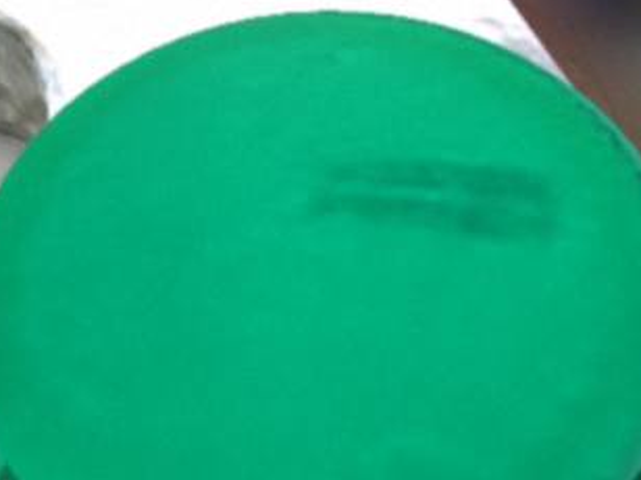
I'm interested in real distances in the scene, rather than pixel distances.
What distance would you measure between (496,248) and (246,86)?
0.096 ft

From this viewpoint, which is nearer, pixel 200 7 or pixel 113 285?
pixel 113 285

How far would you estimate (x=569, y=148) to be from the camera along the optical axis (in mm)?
69

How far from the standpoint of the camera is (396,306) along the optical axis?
0.194 feet

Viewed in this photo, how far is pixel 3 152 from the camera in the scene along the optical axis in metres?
0.402

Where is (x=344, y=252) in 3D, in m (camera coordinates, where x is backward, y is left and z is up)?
(-0.062, -0.002, -0.001)

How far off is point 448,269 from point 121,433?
0.028m

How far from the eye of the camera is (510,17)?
0.483 metres

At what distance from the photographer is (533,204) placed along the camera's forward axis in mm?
65

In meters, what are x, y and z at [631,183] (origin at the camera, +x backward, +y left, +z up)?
(-0.066, -0.029, 0.005)

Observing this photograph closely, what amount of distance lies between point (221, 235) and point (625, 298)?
0.111ft

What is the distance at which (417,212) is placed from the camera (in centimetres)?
6.4

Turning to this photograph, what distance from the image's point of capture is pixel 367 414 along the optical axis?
2.13 inches

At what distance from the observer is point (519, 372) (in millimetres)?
56

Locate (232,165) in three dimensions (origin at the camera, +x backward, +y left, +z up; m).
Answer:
(-0.067, 0.008, 0.007)

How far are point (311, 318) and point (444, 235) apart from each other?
0.045 ft

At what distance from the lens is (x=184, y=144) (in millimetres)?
68

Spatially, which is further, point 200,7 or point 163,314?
point 200,7

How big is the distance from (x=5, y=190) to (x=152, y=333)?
0.065 feet
